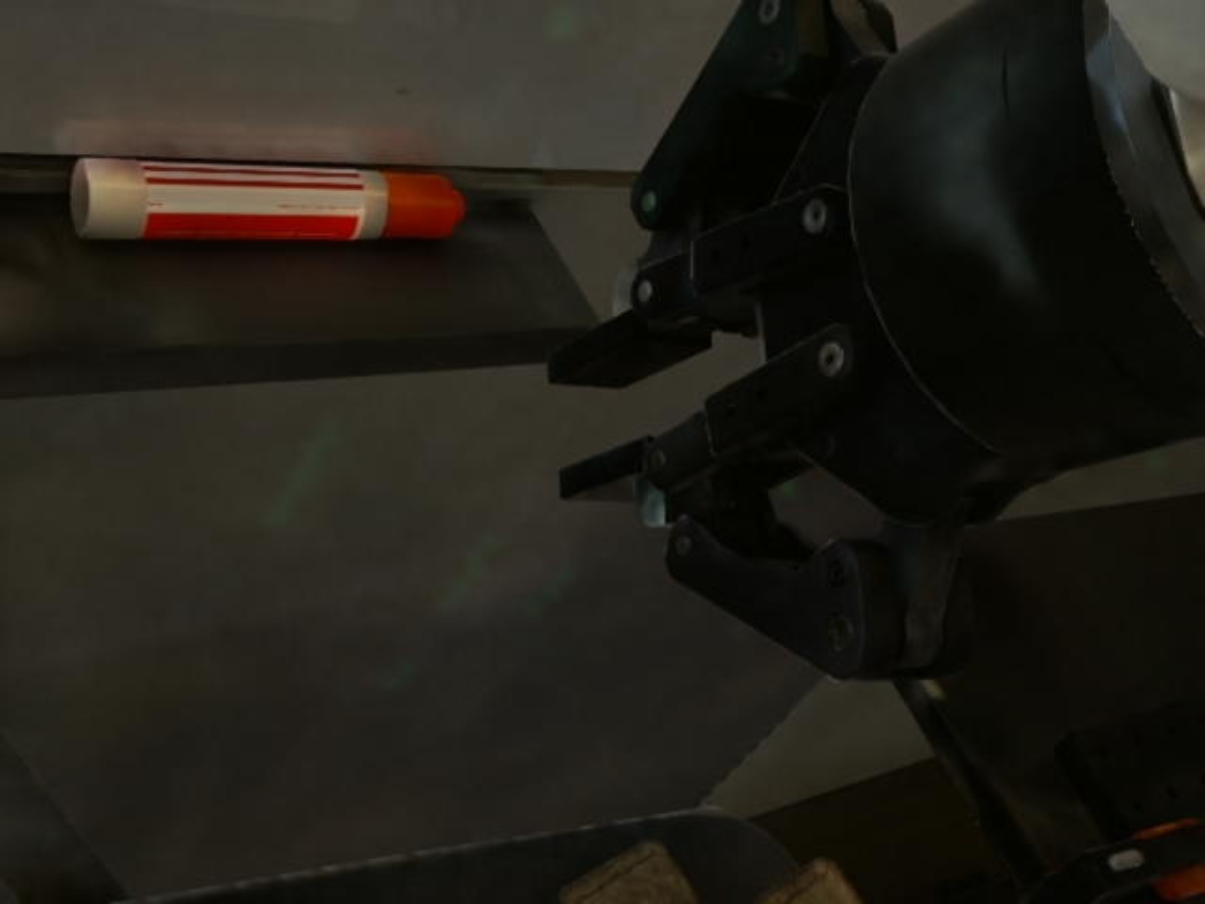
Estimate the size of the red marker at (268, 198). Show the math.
Actual span ≈ 9.8 cm
Opposite edges: (70, 198), (387, 198)
Span in pixels = 387 - 70 = 317 px
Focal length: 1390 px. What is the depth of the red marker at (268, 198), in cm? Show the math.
Distance from the camera = focal length * actual span / span in pixels = 1390 * 9.8 / 317 = 43.0 cm
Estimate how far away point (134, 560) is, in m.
0.594
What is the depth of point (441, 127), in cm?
47.0
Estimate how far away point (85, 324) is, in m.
0.392
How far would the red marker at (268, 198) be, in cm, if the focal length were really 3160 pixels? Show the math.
Distance from the camera = focal length * actual span / span in pixels = 3160 * 9.8 / 317 = 97.7 cm
